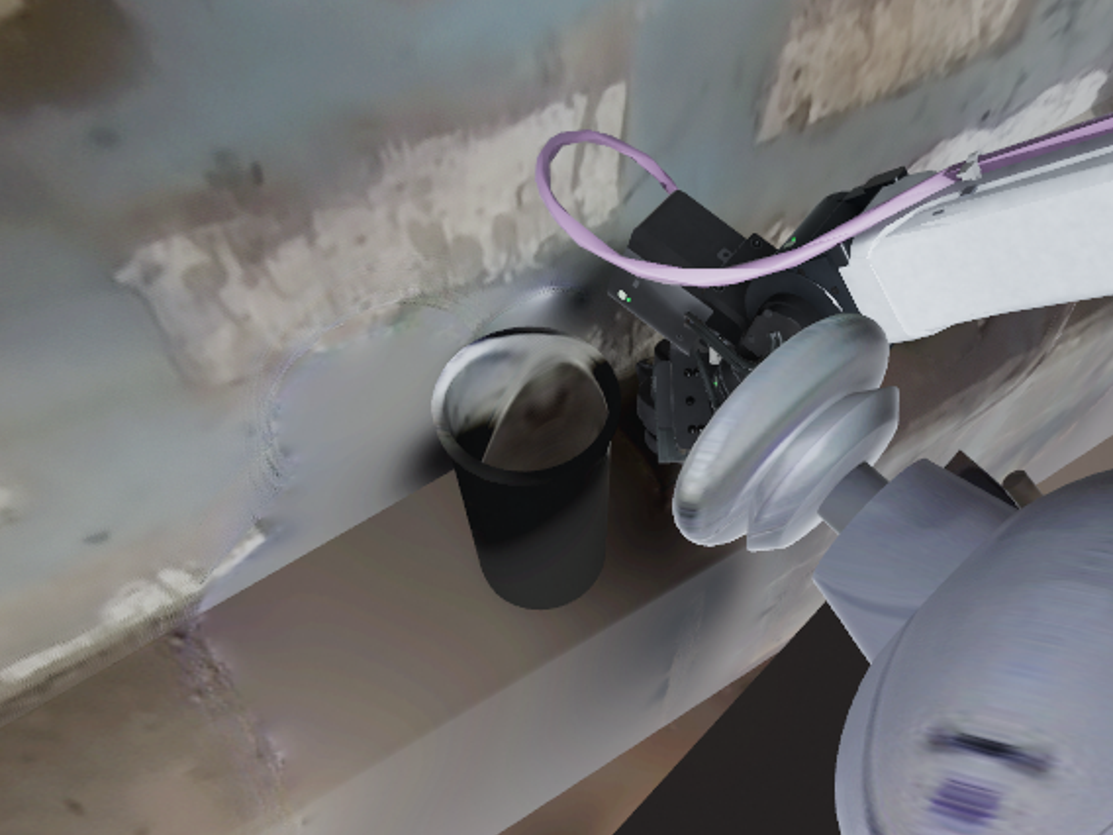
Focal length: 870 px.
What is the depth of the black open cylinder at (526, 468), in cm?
54.4
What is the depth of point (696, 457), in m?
0.278
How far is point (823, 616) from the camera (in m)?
0.450
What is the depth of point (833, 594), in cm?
29.0
